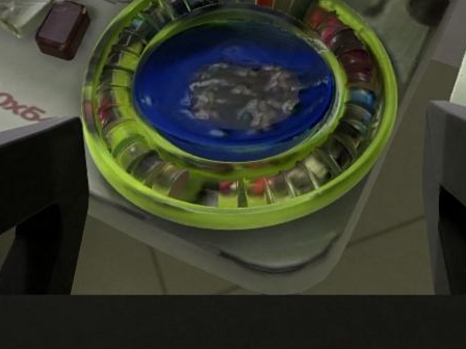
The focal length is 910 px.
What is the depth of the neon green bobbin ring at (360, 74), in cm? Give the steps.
Physical size ≈ 16.3 cm
Edge pixels: (81, 98), (397, 98)
Size in the image = 397 - 81 = 316 px
Distance = focal length · physical size / size in the image = 910 · 16.3 / 316 = 46.9 cm
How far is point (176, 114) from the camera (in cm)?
46.9
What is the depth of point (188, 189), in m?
0.459
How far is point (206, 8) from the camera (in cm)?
49.8
